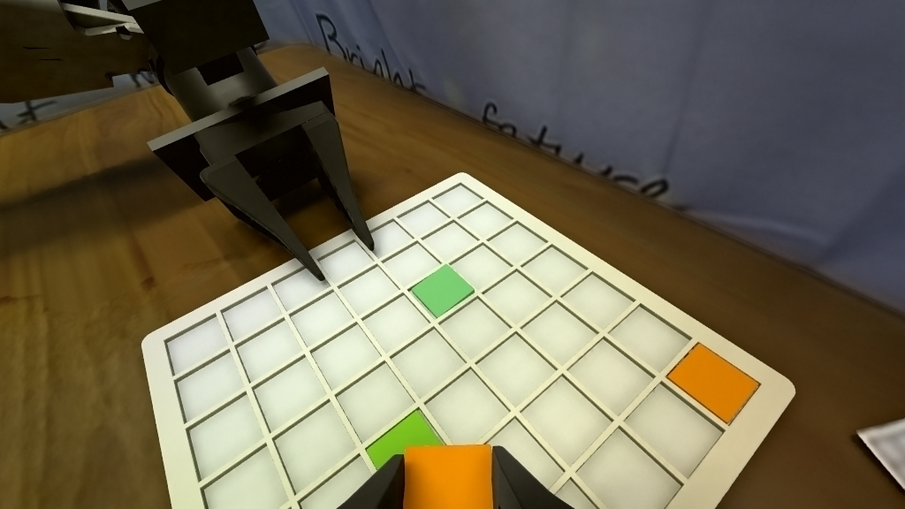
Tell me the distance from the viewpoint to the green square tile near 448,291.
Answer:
20.8 centimetres
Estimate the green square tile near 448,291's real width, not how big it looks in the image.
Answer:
2.6 centimetres
